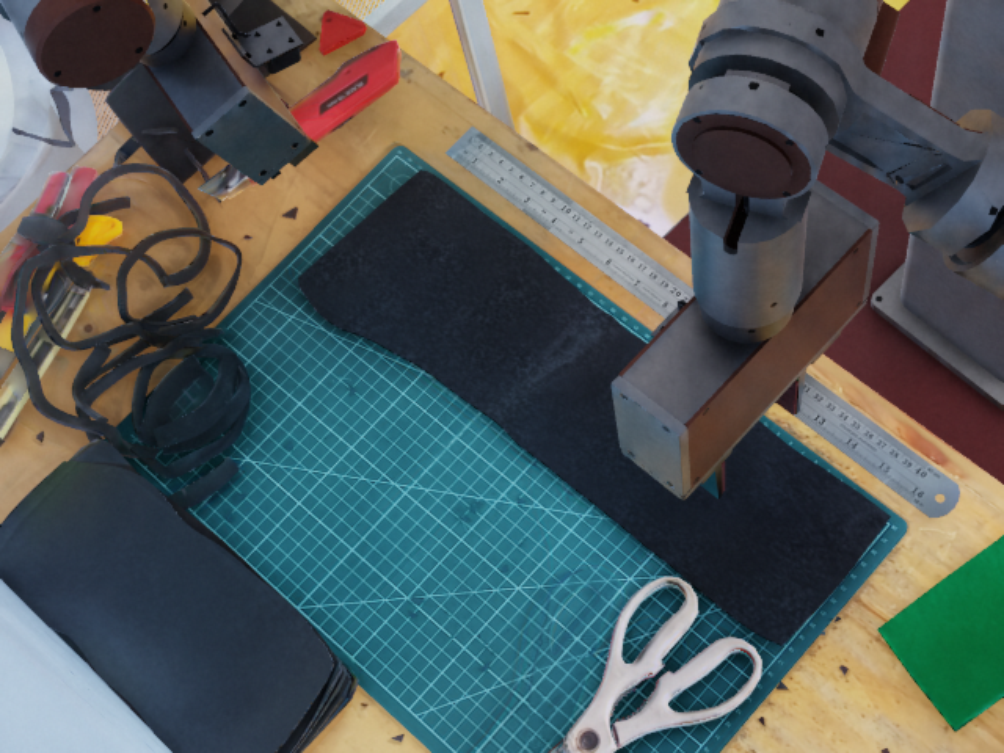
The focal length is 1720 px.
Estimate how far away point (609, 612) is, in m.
1.077
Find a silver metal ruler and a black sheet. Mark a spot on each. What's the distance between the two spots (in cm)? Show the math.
Silver metal ruler: at (595, 250), depth: about 118.1 cm
Black sheet: at (421, 297), depth: about 118.0 cm
Offset in the image plane: about 12.4 cm
Depth offset = 118.1 - 118.0 = 0.1 cm
Straight-line distance = sqrt(offset in the image plane^2 + depth offset^2) = sqrt(12.4^2 + 0.1^2) = 12.4 cm
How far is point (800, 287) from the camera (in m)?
0.807
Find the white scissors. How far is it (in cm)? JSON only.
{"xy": [669, 687], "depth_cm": 104.1}
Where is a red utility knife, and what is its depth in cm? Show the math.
Position in the image: (371, 65)
Opposite edges: (338, 69), (367, 107)
Size in pixels = sqrt((367 - 338)^2 + (107 - 69)^2) = 48 px
Physical size: about 3.5 cm
Distance = focal length * physical size / size in pixels = 1720 * 3.5 / 48 = 125.4 cm
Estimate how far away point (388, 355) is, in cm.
117.1
